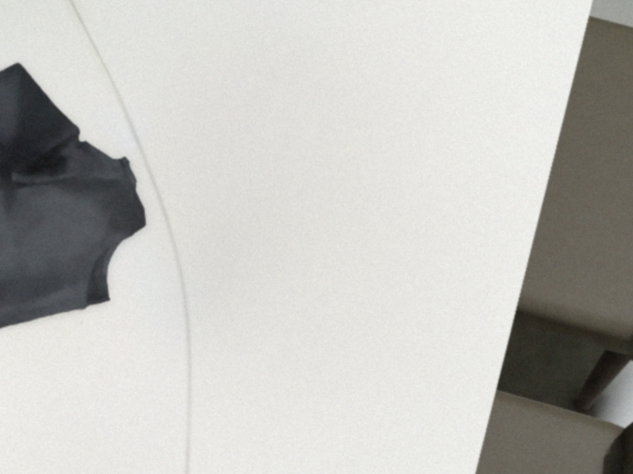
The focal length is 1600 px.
Depth estimate for the spot at pixel (619, 252), please. (in m)

about 2.14 meters

How much farther off is the spot at pixel (625, 130) than the spot at pixel (66, 151) in m?

about 0.37 meters

Which of these is closer to the viewer: the spot at pixel (594, 371) or the spot at pixel (83, 173)?

the spot at pixel (83, 173)

